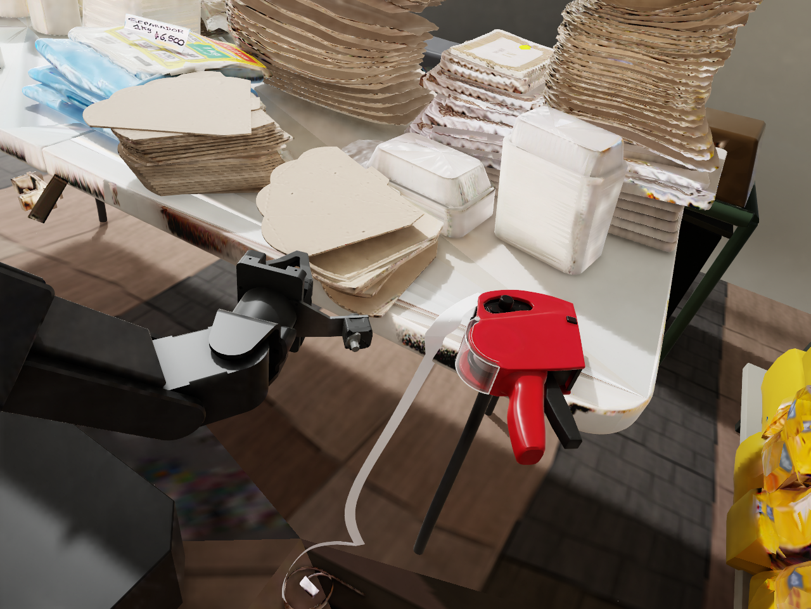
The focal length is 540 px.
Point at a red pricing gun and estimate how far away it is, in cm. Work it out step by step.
Pixel: (543, 349)
Edges: (458, 374), (576, 379)
Size in pixels = sqrt((576 - 458)^2 + (379 - 374)^2) = 118 px
True size: about 13.1 cm
Distance from the camera = focal length * true size / size in pixels = 540 * 13.1 / 118 = 59.9 cm
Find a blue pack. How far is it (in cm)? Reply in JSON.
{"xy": [95, 75], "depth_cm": 85.0}
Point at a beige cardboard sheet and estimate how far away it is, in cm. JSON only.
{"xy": [334, 194], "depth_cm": 72.3}
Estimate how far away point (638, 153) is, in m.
0.84
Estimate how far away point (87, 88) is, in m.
0.86
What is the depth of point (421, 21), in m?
1.06
